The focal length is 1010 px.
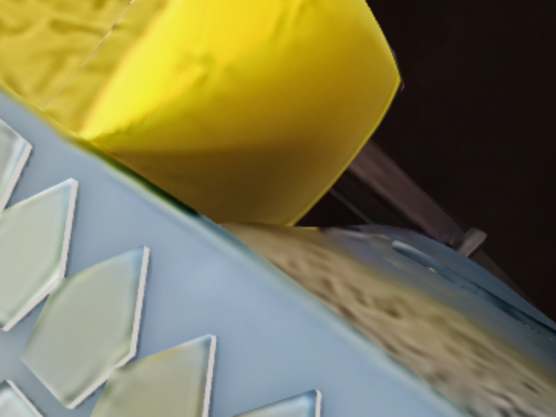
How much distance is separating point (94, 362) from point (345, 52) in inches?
6.61

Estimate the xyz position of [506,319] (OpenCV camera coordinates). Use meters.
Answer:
(0.089, 0.043, 0.390)

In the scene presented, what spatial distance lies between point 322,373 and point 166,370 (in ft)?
0.169

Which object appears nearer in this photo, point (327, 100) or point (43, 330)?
point (43, 330)

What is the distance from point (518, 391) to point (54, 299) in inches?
6.27

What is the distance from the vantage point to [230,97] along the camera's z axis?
1.265 ft

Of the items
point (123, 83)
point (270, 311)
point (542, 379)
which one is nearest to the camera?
point (270, 311)

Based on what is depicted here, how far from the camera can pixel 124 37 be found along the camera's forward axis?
0.384 meters

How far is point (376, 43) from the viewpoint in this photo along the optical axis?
43.9cm

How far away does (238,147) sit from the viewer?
394mm

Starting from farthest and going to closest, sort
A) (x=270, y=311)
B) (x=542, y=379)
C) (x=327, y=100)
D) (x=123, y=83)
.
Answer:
(x=327, y=100) → (x=123, y=83) → (x=542, y=379) → (x=270, y=311)

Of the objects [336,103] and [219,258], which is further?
[336,103]

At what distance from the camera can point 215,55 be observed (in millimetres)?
382

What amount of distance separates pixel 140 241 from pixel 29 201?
0.051 m

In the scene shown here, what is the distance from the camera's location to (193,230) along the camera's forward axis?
0.339 metres

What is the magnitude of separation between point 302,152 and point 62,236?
0.354 ft

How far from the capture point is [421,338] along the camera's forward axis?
1.119 ft

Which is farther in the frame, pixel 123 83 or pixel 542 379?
pixel 123 83

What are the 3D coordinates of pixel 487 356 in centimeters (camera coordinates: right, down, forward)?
(7.2, 5.1, 34.3)

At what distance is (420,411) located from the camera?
286 millimetres

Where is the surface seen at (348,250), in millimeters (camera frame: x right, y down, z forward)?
(28, 17, 400)

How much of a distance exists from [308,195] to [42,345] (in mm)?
140

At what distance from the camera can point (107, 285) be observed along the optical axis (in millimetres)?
341
